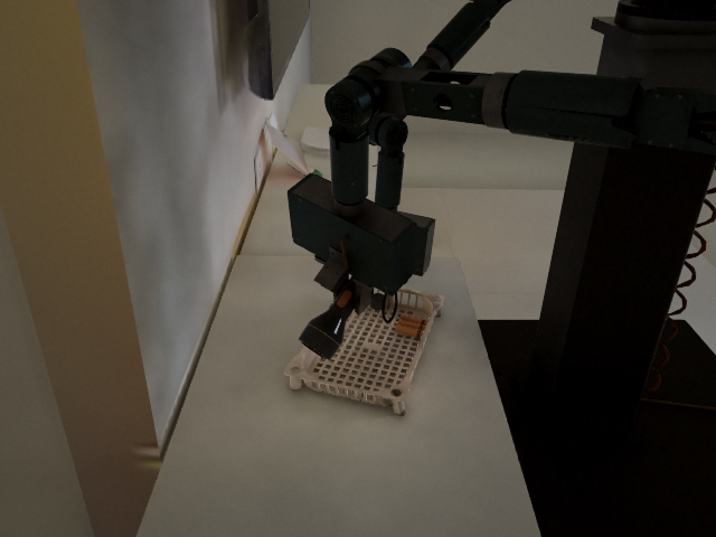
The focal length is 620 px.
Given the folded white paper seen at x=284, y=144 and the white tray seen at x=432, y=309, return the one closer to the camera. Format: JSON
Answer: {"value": "white tray"}
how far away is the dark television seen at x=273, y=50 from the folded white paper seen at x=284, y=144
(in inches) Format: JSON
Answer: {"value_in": 19.1}
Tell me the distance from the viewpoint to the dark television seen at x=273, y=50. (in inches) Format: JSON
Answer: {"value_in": 43.5}
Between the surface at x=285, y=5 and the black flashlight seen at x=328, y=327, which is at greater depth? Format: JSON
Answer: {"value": "surface at x=285, y=5"}
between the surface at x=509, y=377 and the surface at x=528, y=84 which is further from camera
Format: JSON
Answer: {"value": "surface at x=509, y=377"}
